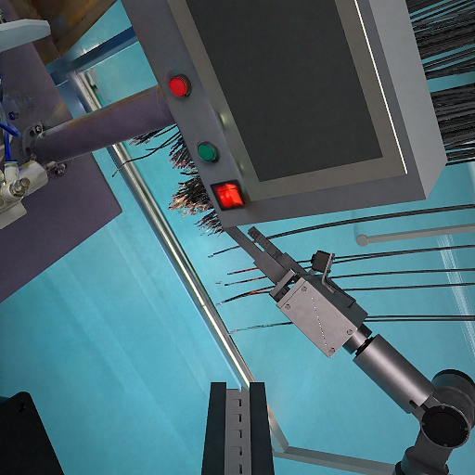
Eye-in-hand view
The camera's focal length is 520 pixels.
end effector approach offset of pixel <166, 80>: 34.5 centimetres
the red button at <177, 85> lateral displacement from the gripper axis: left: 4.8 centimetres
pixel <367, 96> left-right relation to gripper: right
